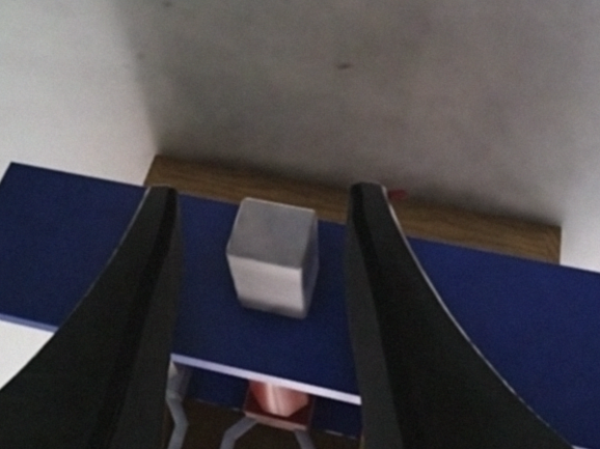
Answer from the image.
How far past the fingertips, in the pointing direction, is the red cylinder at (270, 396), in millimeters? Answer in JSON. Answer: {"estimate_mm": 12}
